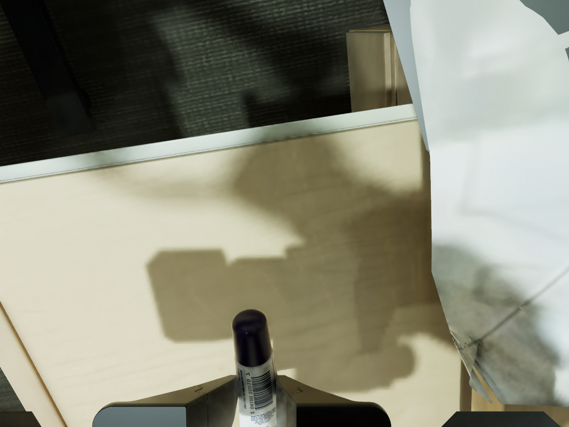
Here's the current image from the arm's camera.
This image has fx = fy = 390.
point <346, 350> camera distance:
26.1 cm
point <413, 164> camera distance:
21.0 cm
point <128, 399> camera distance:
26.8 cm
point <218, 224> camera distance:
21.8 cm
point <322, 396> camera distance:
13.3 cm
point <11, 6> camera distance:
69.8 cm
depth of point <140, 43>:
79.9 cm
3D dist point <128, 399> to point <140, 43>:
73.4 cm
